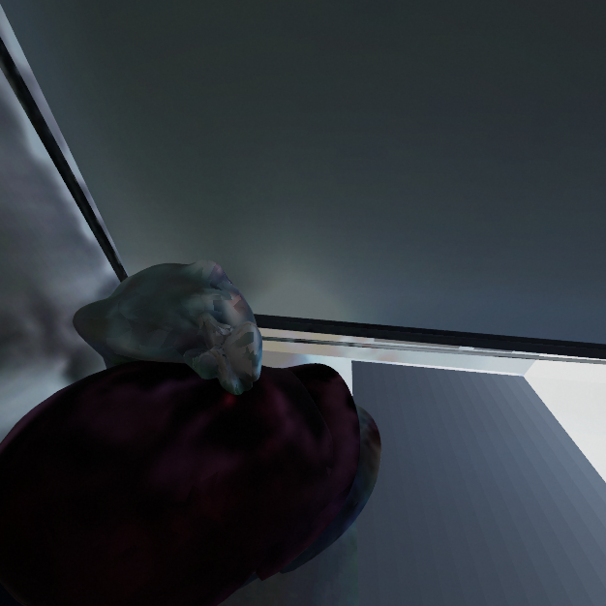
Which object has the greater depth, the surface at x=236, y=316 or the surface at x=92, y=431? The surface at x=236, y=316.
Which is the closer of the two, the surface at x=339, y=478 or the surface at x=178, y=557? The surface at x=178, y=557.
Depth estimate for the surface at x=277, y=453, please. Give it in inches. 5.6 in.
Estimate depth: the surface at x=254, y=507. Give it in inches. 4.8 in.
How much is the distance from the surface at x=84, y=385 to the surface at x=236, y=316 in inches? 3.7 in.
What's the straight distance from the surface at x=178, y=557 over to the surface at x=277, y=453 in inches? 2.5 in.
